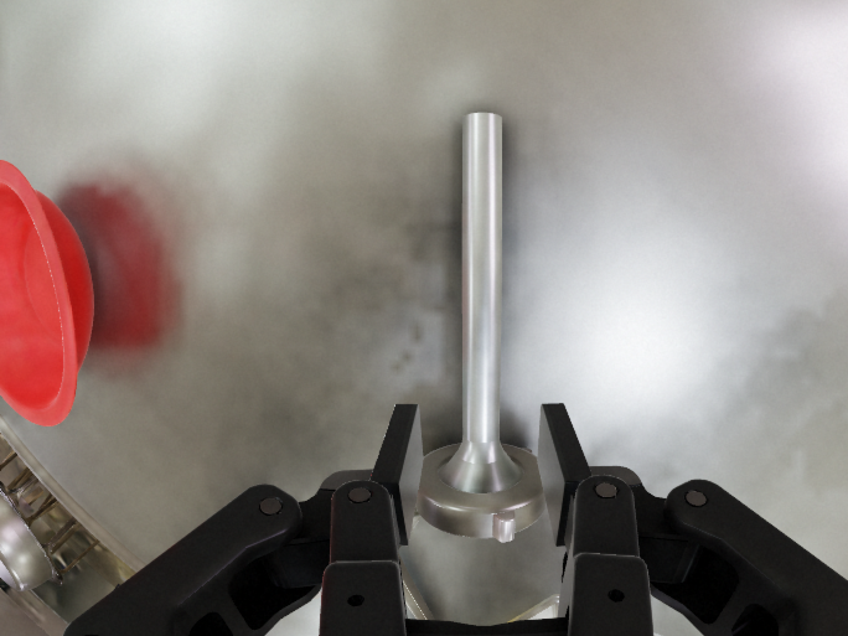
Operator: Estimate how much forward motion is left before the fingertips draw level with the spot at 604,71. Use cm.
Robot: approx. 9.2 centimeters
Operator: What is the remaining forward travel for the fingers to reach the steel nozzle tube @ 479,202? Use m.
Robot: approx. 0.070 meters
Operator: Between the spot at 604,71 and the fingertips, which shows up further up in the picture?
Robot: the spot at 604,71
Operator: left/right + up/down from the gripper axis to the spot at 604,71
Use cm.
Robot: right 5.9 centimeters, up 12.8 centimeters
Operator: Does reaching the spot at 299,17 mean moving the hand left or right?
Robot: left
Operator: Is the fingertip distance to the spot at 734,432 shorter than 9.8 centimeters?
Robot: no
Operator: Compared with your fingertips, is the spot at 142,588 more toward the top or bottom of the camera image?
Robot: bottom
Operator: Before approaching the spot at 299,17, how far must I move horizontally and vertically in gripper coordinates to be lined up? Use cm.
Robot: left 8.9 centimeters, up 16.1 centimeters
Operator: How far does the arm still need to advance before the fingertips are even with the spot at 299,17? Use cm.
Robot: approx. 9.4 centimeters
